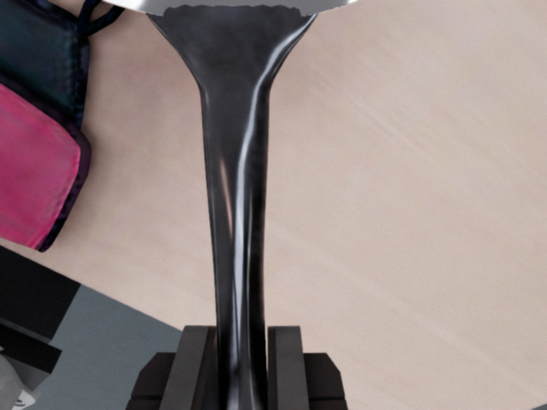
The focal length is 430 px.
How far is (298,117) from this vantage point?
25.0 cm

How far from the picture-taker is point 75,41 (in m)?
0.22

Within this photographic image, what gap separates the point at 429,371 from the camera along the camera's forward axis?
40.7 cm

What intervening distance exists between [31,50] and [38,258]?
0.17 metres

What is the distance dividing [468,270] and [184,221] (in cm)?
21.1

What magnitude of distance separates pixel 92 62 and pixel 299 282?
0.687 ft

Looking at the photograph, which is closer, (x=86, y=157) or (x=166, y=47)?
(x=166, y=47)

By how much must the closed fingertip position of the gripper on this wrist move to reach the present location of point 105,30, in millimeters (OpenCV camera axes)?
(-81, -127, 138)

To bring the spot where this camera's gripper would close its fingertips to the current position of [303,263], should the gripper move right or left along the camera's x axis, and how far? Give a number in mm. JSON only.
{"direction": "right", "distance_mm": 29}

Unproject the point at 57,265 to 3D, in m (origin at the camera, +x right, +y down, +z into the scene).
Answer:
(-0.171, 0.048, 0.342)

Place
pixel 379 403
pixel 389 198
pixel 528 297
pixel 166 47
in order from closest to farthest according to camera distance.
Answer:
pixel 166 47 < pixel 389 198 < pixel 528 297 < pixel 379 403

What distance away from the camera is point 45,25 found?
0.22 m

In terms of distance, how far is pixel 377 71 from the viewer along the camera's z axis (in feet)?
0.76

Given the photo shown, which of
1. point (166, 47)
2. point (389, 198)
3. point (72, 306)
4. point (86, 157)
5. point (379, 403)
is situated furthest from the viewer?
point (72, 306)

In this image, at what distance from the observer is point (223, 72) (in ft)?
0.22

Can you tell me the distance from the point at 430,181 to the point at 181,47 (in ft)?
0.78

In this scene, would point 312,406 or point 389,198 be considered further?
point 389,198

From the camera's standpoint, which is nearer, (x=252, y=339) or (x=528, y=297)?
(x=252, y=339)

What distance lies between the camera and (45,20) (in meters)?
0.22

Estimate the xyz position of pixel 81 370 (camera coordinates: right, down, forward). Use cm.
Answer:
(-79.9, 68.9, 180.1)

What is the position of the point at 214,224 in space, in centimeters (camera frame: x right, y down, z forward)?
(-1.0, 0.3, 7.3)

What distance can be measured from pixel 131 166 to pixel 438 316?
267mm

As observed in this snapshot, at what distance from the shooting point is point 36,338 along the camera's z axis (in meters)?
0.41

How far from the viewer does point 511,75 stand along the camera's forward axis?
22.8 cm

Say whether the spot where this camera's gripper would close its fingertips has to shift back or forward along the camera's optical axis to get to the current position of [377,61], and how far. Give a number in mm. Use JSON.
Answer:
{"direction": "forward", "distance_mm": 140}

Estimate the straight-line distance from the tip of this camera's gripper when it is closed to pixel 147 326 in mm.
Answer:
1613

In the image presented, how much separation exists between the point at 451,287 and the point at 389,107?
0.17 m
